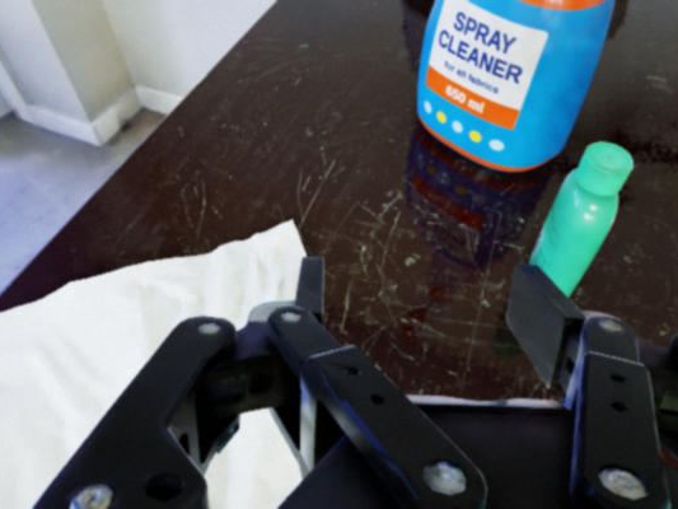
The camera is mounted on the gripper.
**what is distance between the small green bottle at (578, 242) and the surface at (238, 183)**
Roughly 22.6 cm

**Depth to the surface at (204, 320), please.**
Roughly 11.8 cm

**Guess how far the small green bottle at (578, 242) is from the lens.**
Roughly 25.9 cm

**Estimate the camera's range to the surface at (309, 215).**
Roughly 34.9 cm

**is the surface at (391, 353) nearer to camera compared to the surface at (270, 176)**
Yes

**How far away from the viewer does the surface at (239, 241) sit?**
Roughly 33.2 cm

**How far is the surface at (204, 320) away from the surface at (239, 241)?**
Roughly 21.8 cm

